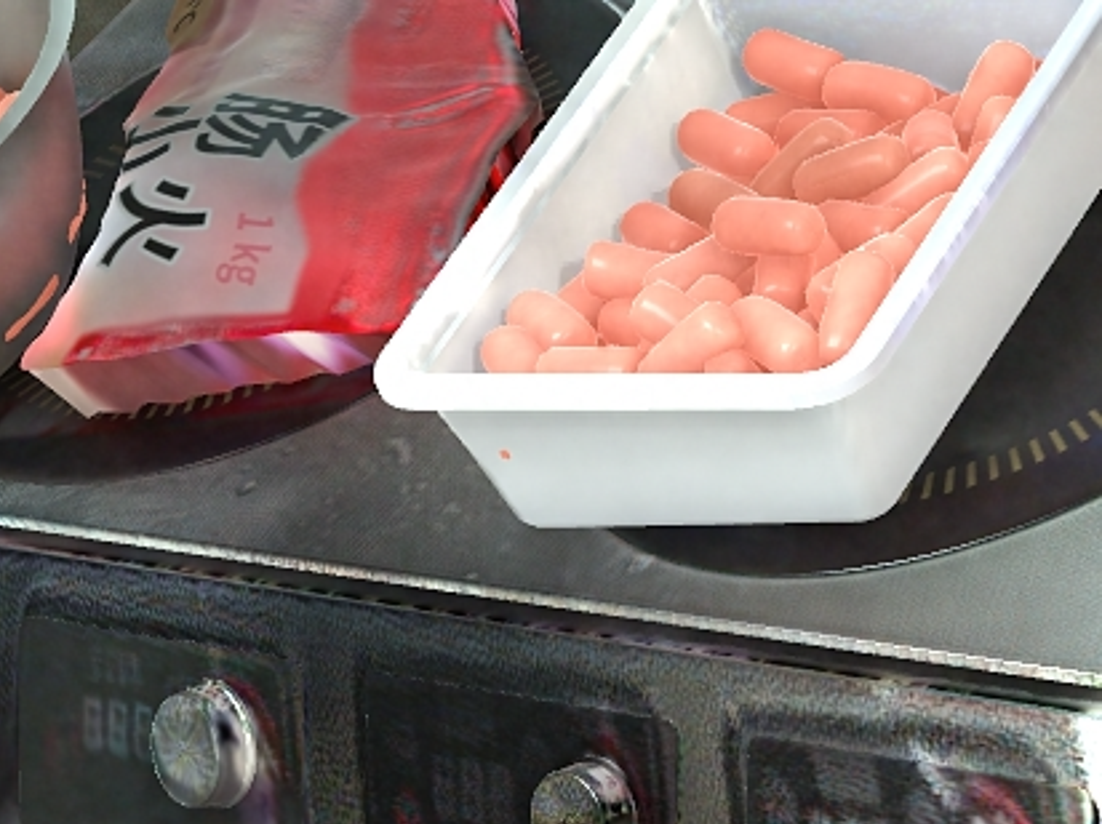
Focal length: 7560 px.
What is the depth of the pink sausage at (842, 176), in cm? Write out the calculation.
Real span ≈ 4.0 cm
Edges: (795, 194), (908, 152)
Apparent span = √((908 - 795)² + (194 - 152)²) = 121 px
Distance from the camera = focal length · real span / apparent span = 7560 · 4.0 / 121 = 249.9 cm
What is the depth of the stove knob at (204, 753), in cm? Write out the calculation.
Real span ≈ 4.2 cm
Edges: (204, 680), (204, 804)
Apparent span = 804 - 680 = 124 px
Distance from the camera = focal length · real span / apparent span = 7560 · 4.2 / 124 = 256.1 cm
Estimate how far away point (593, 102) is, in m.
2.499
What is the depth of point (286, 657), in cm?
251.4
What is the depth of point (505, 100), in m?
2.648
